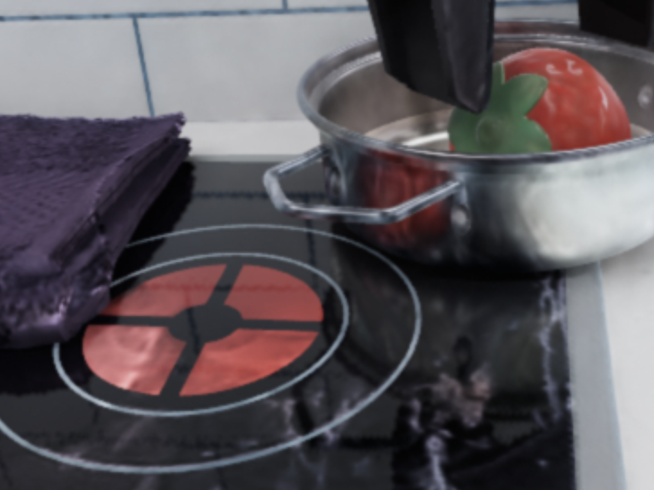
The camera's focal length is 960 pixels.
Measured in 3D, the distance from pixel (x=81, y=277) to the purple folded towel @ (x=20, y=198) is 39 mm.
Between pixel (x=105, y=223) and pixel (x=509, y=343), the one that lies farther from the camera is pixel (x=105, y=223).
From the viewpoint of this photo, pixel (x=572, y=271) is 208 mm away.
